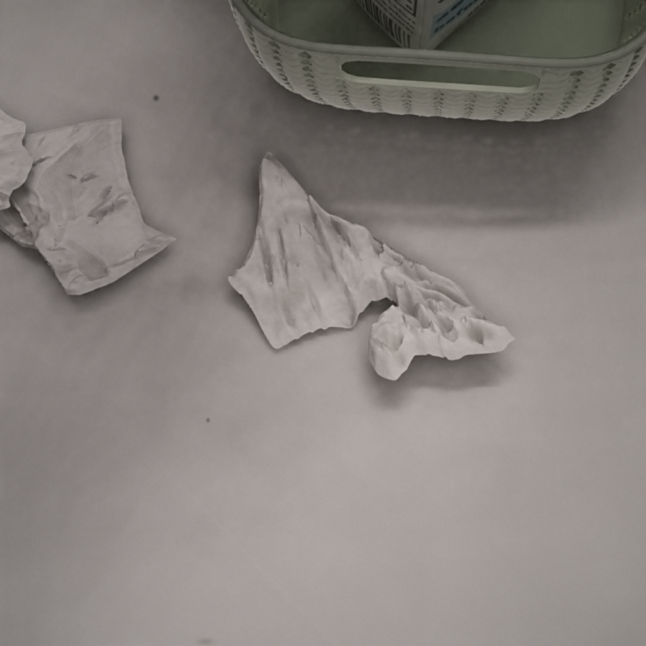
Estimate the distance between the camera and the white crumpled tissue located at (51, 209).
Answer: 654 mm
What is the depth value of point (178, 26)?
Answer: 684 mm
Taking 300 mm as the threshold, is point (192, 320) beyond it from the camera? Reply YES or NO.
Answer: YES
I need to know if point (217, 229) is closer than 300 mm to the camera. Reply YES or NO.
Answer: NO
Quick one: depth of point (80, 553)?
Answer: 630 mm
